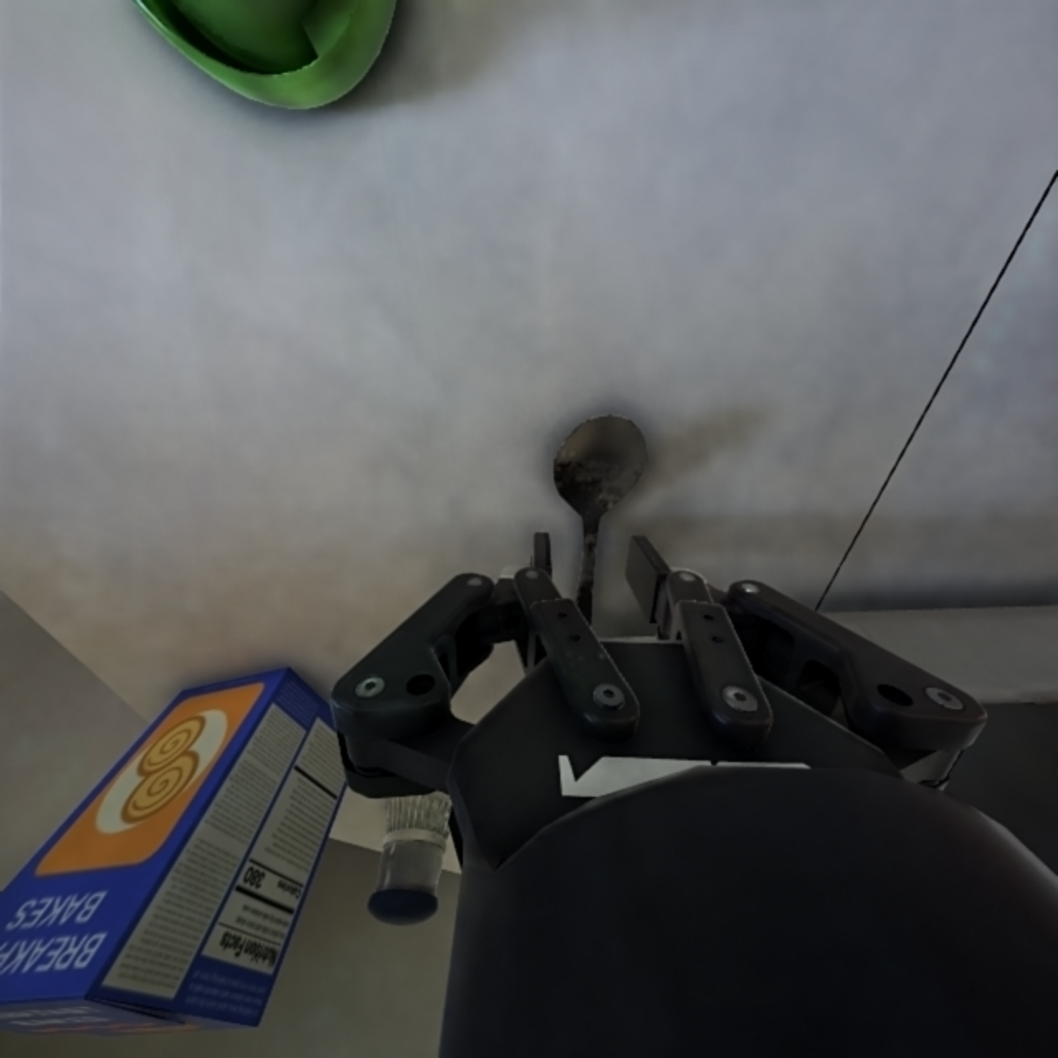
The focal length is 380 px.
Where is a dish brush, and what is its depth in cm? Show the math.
Position in the image: (410, 855)
Opposite edges: (383, 840), (446, 848)
Size in the image = sqrt((446 - 383)^2 + (848 - 840)^2) = 64 px
Physical size ≈ 5.5 cm
Depth = focal length * physical size / size in the image = 380 * 5.5 / 64 = 32.7 cm
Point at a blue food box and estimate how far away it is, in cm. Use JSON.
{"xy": [151, 888], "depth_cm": 15.8}
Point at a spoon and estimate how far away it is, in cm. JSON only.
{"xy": [602, 468], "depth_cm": 16.2}
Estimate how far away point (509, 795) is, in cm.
6.0
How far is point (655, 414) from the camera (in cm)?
15.4
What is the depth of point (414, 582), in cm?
20.6
